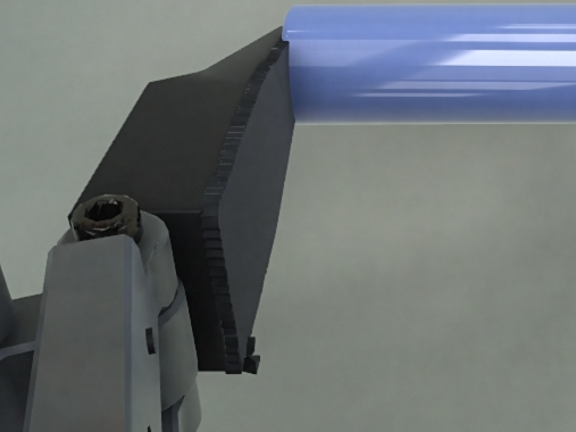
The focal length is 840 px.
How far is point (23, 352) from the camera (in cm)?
6.8
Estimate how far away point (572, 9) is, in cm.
12.0
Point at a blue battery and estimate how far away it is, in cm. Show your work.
Position in the image: (478, 56)
Opposite edges: (511, 3), (512, 123)
Span in the image = sqrt((512 - 511)^2 + (123 - 3)^2) = 120 px
Actual span: about 1.7 cm
Distance from the camera = focal length * actual span / span in the image = 840 * 1.7 / 120 = 11.9 cm
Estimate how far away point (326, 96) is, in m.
0.118
